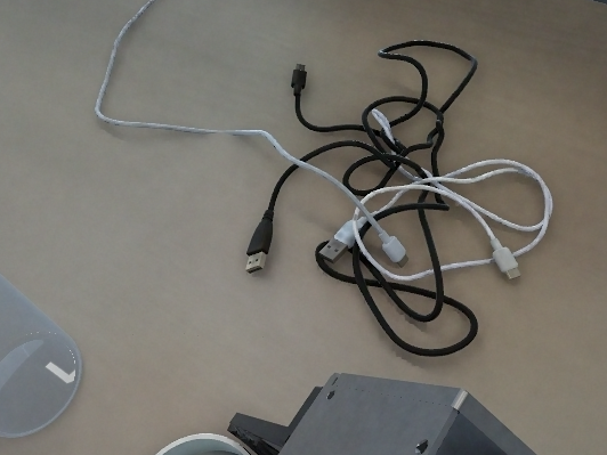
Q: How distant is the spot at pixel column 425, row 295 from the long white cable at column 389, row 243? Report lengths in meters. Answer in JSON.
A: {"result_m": 0.037}
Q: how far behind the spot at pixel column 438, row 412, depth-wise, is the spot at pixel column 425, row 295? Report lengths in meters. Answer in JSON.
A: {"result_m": 0.196}
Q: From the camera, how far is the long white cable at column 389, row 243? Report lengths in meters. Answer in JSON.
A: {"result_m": 0.374}
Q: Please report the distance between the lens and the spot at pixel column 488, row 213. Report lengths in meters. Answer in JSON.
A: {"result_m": 0.384}
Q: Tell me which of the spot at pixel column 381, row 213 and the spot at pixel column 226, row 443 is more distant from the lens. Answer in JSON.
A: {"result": "spot at pixel column 381, row 213"}
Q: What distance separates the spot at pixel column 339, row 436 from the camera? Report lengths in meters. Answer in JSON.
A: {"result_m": 0.207}
